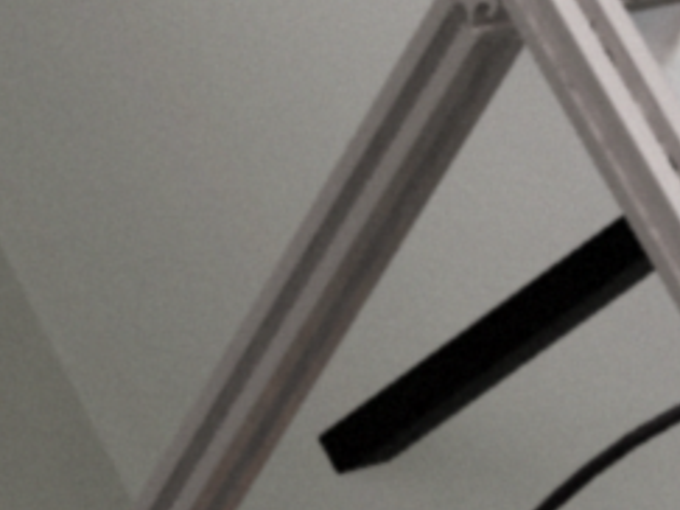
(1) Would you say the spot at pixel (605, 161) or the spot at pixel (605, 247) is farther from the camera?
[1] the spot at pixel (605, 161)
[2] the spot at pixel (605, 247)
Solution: 2
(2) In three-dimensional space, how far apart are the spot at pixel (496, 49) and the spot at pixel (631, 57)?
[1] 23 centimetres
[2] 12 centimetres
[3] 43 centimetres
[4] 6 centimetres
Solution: 4
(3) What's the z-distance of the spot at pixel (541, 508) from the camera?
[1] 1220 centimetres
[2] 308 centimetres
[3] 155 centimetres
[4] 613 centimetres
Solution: 3
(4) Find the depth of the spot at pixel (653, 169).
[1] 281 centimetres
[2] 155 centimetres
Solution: 2
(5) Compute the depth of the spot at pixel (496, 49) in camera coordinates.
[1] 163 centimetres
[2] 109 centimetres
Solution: 1
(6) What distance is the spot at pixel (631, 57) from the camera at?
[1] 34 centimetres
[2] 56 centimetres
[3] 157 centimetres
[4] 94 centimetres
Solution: 3
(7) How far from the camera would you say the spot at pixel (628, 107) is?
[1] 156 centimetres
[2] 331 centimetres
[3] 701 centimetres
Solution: 1
